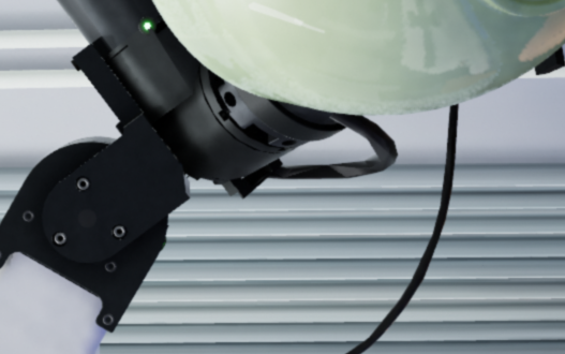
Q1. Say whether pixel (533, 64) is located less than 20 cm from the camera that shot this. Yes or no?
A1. No.

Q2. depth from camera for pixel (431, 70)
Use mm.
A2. The camera is 301 mm from pixel (431, 70).

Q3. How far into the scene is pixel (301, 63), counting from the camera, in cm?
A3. It's roughly 30.2 cm from the lens.

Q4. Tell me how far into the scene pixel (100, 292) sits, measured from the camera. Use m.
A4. Maybe 0.491 m.

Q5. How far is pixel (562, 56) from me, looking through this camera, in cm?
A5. It's 48.1 cm away.

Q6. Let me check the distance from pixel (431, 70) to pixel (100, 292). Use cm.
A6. I'd say 22.9 cm.

